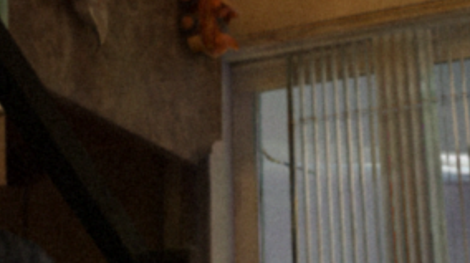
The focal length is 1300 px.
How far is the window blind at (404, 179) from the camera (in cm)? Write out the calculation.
Actual size ≈ 10.7 cm
Edges: (372, 183), (441, 175)
Size in pixels = √((441 - 372)² + (183 - 175)²) = 69 px
Distance = focal length × actual size / size in pixels = 1300 × 10.7 / 69 = 201.6 cm
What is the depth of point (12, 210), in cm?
219.8
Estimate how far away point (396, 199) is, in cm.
192.3
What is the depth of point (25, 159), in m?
1.935
